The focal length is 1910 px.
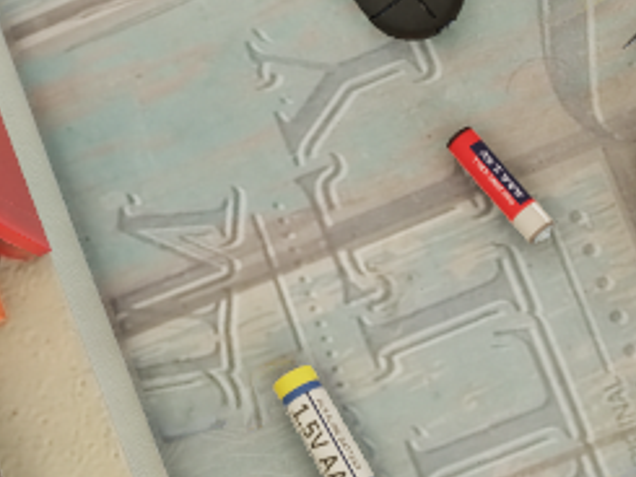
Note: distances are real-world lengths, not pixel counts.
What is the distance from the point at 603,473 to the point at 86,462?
0.16m

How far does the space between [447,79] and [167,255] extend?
0.357ft

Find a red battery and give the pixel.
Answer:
[528, 216]

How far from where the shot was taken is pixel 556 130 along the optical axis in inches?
24.22

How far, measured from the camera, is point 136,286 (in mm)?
631

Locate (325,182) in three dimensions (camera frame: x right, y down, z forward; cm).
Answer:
(0.3, -1.8, 62.6)

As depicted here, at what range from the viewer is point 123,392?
0.60m

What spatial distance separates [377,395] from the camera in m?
0.61

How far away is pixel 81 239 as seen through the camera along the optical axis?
63.8cm

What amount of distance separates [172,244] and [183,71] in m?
0.06

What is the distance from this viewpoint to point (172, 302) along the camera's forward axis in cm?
62.7

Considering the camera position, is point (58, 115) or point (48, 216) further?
point (58, 115)

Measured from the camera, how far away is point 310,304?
2.028 ft

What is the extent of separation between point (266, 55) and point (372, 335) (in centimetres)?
10.2

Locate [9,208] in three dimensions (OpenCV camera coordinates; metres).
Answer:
(-0.090, -0.009, 0.559)

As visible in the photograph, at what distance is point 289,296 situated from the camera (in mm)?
620
